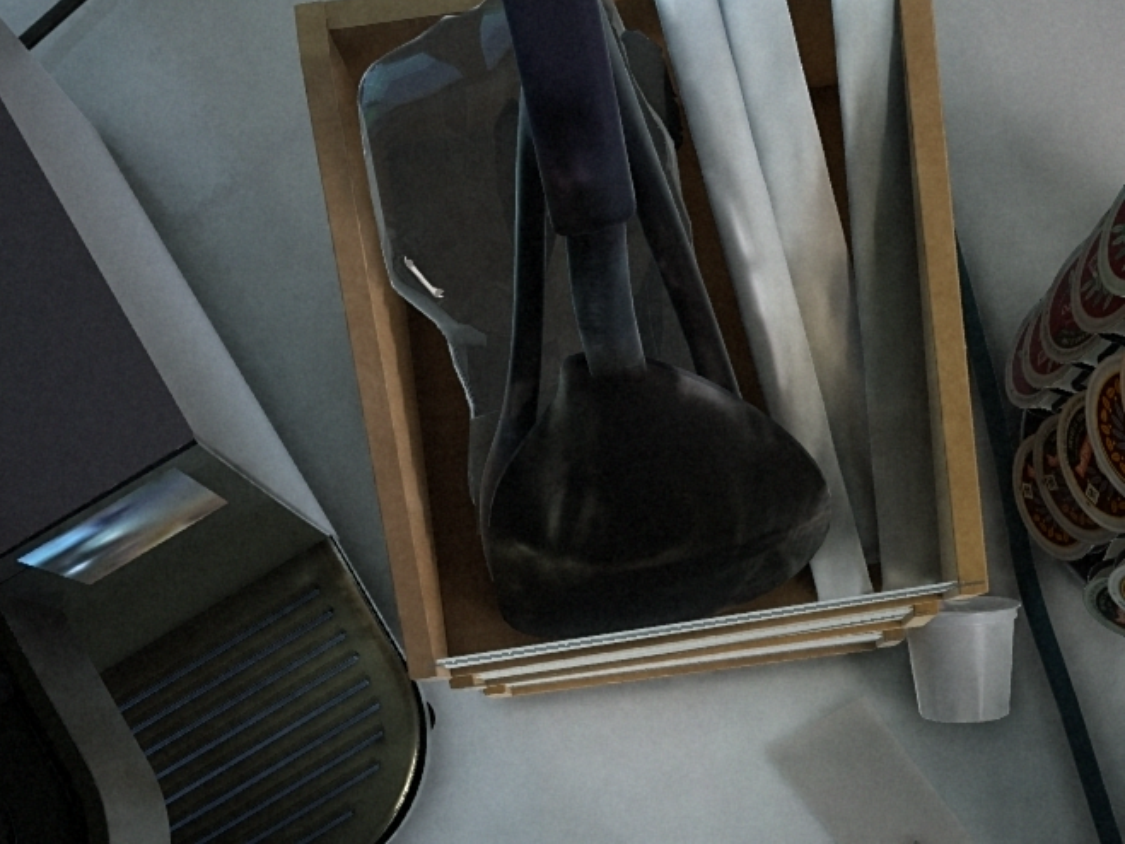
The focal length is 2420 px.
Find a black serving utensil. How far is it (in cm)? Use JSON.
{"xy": [697, 511], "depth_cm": 69.2}
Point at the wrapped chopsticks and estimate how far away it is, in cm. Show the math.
Position in the image: (712, 93)
Edge pixels: (735, 292), (790, 277)
Size in the image = √((790 - 735)² + (292 - 277)²) = 57 px
True size ≈ 1.6 cm
Distance from the camera = focal length × true size / size in the image = 2420 × 1.6 / 57 = 67.9 cm
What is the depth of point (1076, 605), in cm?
100.6
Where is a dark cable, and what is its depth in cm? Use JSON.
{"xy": [973, 347], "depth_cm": 101.2}
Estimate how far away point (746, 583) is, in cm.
72.4
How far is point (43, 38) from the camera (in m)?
1.065
